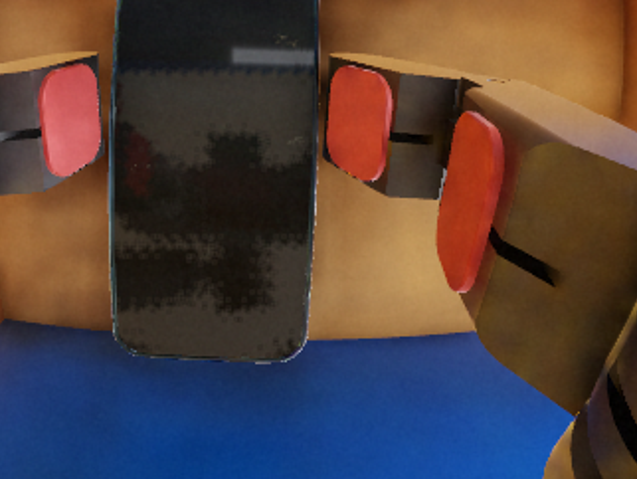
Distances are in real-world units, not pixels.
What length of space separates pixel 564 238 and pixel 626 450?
0.034 meters

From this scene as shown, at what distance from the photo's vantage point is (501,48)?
8.17 inches

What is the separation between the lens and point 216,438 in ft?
0.541

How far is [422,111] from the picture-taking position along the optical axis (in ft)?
0.404

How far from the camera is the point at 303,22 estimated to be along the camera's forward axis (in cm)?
15.3

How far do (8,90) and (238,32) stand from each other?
8.5cm

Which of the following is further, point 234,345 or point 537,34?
point 537,34

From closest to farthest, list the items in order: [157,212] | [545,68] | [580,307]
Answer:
[580,307] → [157,212] → [545,68]

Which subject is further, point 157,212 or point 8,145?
point 157,212

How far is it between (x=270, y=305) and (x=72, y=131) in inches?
3.84

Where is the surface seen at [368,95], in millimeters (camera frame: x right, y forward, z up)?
(16, 128, 42)

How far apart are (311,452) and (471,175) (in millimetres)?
130

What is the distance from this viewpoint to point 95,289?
214 millimetres

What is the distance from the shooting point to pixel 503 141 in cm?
7.3

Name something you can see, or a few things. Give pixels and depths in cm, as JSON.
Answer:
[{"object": "black smartphone", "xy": [218, 187], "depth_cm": 16.0}]

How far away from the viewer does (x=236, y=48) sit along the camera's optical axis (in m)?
0.150

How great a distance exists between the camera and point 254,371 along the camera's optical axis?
0.212 m

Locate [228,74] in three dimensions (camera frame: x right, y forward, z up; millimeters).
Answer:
(-32, 152, 60)
